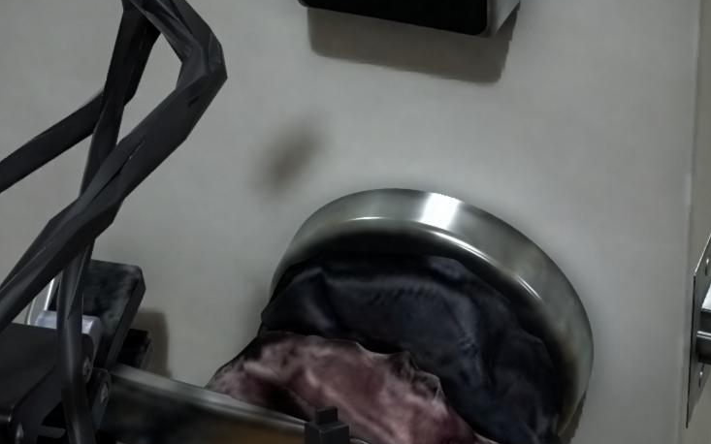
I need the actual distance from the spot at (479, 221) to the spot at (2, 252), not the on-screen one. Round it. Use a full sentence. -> A string stretched from the spot at (479, 221) to the spot at (2, 252) would measure 16 cm.
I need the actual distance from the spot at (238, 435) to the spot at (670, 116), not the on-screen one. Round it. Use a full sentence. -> A string stretched from the spot at (238, 435) to the spot at (670, 116) would measure 14 cm.
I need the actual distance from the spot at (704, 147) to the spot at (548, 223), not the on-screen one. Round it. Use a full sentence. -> A string stretched from the spot at (704, 147) to the spot at (548, 223) would measure 5 cm.
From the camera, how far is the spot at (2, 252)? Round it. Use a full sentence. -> In camera coordinates, the spot at (2, 252) has a depth of 72 cm.
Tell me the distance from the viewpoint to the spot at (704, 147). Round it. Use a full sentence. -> The depth of the spot at (704, 147) is 62 cm.
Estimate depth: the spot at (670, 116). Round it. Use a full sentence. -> The spot at (670, 116) lies at roughly 60 cm from the camera.
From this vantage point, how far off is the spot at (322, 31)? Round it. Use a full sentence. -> The spot at (322, 31) has a depth from the camera of 62 cm.
